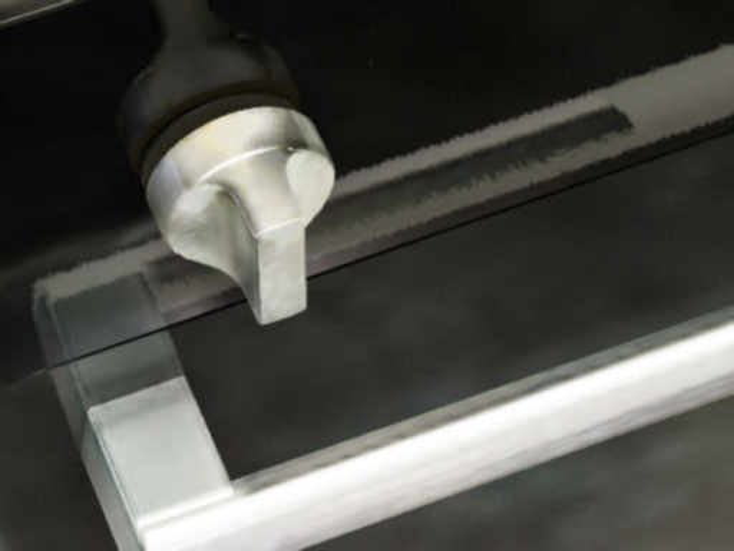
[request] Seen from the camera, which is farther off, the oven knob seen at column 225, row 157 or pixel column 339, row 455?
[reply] pixel column 339, row 455
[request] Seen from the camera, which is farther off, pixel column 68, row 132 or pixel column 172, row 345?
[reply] pixel column 172, row 345
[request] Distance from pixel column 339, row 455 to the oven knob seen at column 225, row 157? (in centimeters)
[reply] roughly 11 cm
